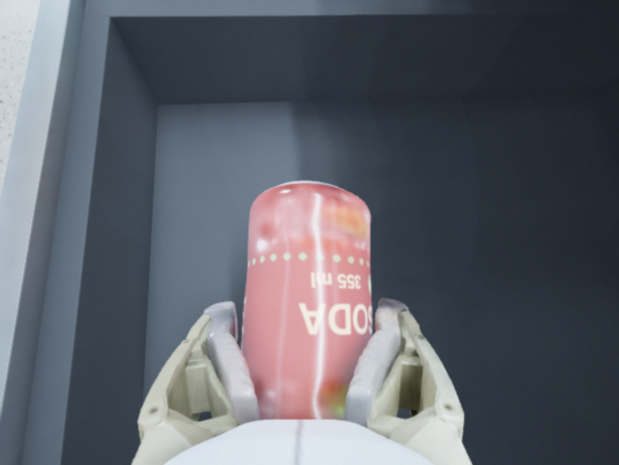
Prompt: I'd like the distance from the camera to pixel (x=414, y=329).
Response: 14.7 centimeters

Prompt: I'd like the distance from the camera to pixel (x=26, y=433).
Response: 16.1 centimeters

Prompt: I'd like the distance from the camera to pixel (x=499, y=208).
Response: 32.2 centimeters

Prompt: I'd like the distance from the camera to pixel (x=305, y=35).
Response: 27.0 centimeters

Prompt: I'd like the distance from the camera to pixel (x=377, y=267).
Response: 29.6 centimeters

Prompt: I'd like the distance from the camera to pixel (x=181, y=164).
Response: 31.4 centimeters

